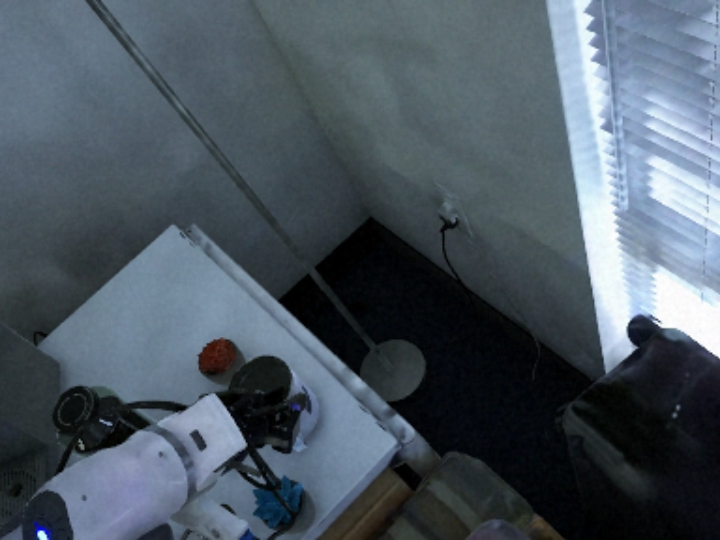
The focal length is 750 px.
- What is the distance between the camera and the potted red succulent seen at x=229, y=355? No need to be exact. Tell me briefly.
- That's 1.0 m.
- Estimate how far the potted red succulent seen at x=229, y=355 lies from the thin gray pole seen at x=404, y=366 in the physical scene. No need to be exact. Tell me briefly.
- Best guess: 0.8 m.
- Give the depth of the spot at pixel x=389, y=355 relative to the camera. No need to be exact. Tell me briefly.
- About 1.8 m.
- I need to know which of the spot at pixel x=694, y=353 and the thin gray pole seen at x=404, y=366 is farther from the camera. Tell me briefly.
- The thin gray pole seen at x=404, y=366, I'd say.
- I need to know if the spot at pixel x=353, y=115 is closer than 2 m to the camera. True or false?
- true
